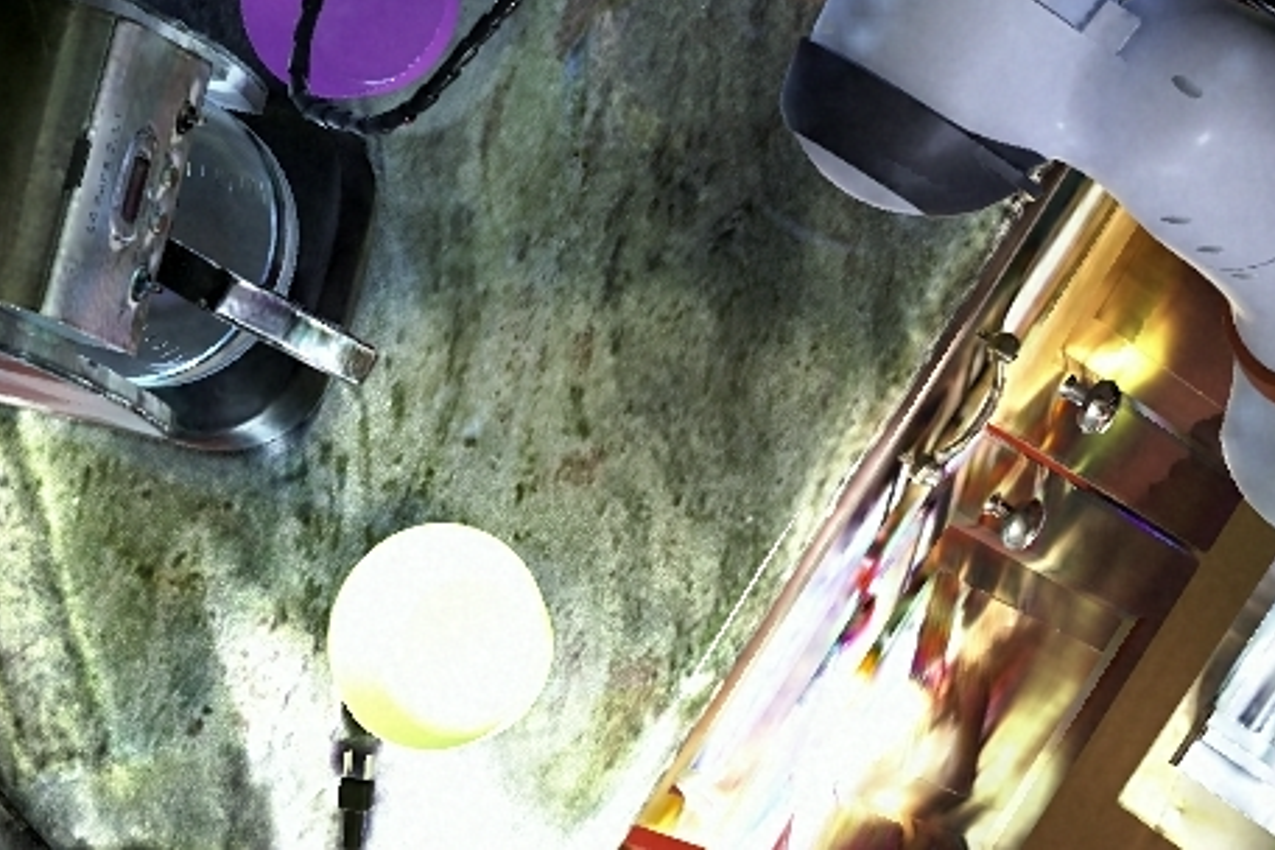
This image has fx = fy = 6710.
- Give your best guess for how wide the pale yellow bowl near [473, 638] is. Reply in plain English.
- From the image, the width of the pale yellow bowl near [473, 638] is estimated at 0.12 m.
